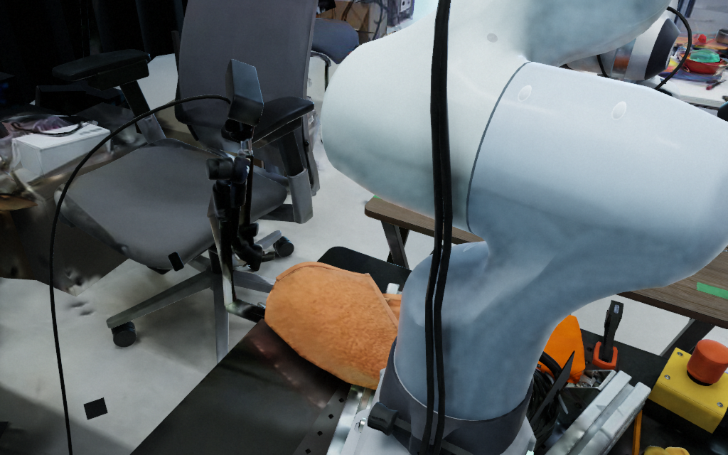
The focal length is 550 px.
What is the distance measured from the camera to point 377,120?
32.6 cm

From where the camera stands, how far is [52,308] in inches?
25.75

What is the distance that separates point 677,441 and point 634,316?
1.337 meters

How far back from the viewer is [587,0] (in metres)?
0.325

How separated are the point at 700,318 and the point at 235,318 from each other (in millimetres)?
1296

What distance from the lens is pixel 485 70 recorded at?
30.9cm

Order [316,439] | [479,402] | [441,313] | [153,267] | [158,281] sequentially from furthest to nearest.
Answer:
[158,281] → [153,267] → [316,439] → [479,402] → [441,313]

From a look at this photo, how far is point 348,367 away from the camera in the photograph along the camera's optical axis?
634mm

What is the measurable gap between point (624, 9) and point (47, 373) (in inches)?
66.10

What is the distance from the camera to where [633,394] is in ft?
2.076

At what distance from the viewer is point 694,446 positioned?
640 millimetres

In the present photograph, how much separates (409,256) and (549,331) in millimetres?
1683

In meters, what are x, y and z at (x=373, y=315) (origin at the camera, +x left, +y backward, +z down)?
(-0.012, -0.689, 0.109)

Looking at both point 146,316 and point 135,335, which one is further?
point 146,316

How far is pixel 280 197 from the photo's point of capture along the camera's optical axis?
1.438 meters

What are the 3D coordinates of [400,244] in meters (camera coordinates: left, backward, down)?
(-0.080, -1.218, 0.037)

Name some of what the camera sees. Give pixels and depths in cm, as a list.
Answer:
- coiled black cable (557, 399): 63.5 cm
- clamp (601, 352): 72.6 cm

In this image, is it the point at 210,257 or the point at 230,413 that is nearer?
the point at 230,413
